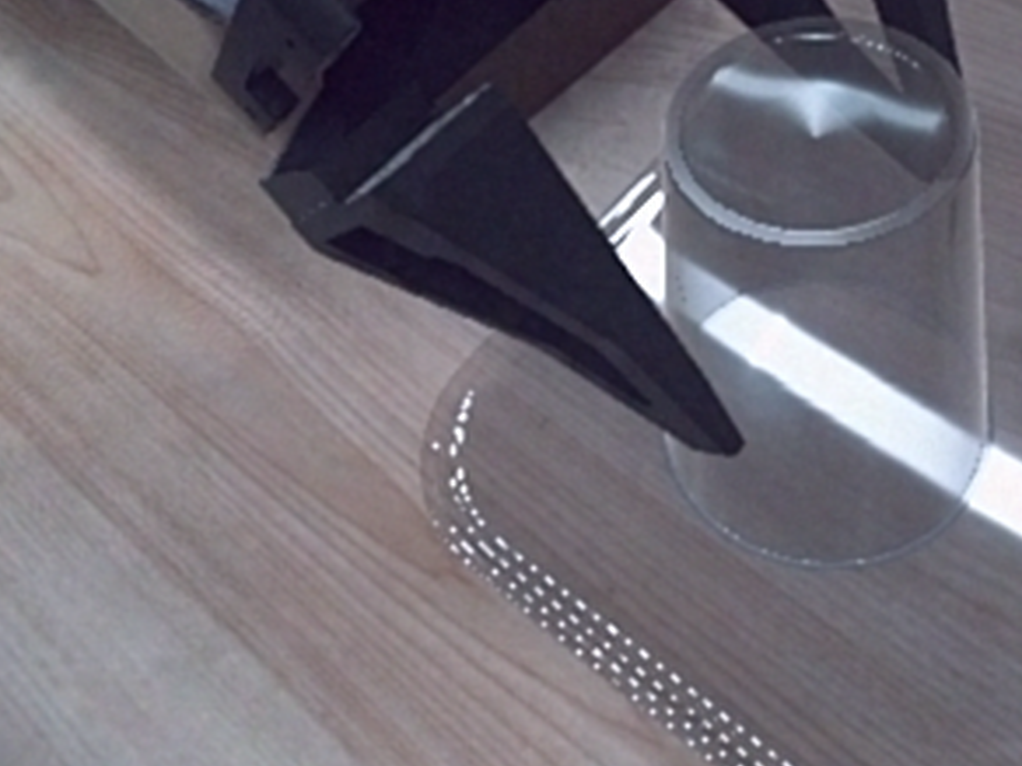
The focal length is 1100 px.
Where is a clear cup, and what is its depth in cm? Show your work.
Position in the image: (869, 120)
Edges: (661, 296), (982, 287)
Apparent size = √((982 - 661)² + (296 - 287)²) = 321 px
Actual size ≈ 5.3 cm
Depth = focal length · actual size / apparent size = 1100 · 5.3 / 321 = 18.2 cm
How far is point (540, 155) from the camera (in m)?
0.144
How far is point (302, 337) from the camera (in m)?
0.281
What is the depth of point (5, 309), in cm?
30.4
